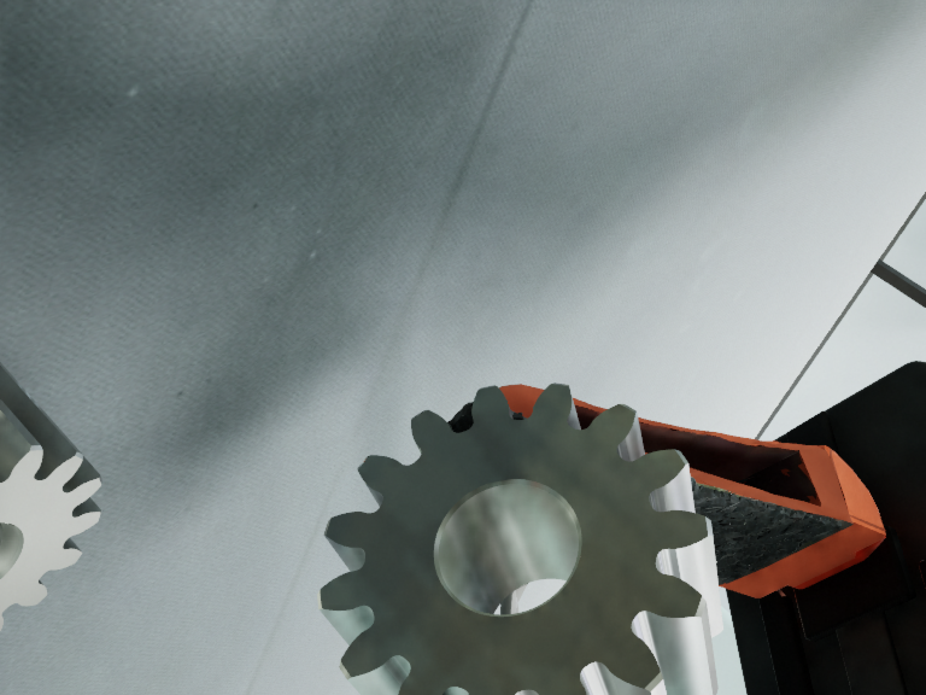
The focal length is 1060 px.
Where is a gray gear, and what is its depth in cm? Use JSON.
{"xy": [643, 536], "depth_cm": 10.9}
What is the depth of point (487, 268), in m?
0.294
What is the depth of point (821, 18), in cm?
36.6
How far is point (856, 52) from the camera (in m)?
0.418
